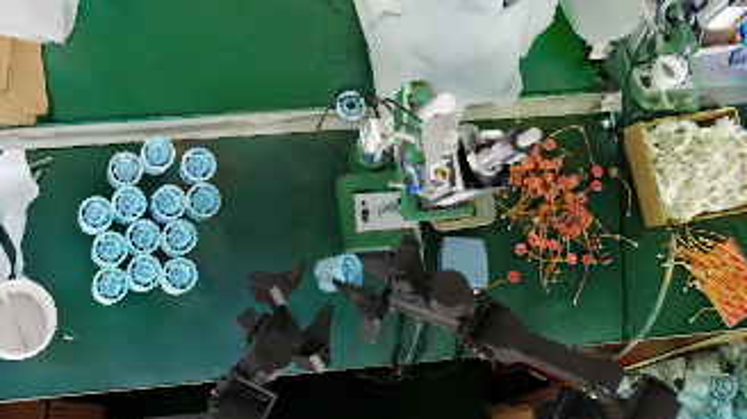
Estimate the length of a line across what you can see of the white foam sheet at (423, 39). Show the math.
Physical span ≈ 27.7 cm
Edge pixels: (369, 33), (521, 51)
Apparent span = √((521 - 369)² + (51 - 33)²) = 153 px
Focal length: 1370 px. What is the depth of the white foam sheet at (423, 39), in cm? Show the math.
Distance = focal length × physical span / apparent span = 1370 × 27.7 / 153 = 248.0 cm
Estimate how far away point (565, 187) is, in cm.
240.7
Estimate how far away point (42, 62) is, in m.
2.306
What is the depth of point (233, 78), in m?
2.365
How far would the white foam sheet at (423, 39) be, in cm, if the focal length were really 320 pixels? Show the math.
Distance = focal length × physical span / apparent span = 320 × 27.7 / 153 = 57.9 cm
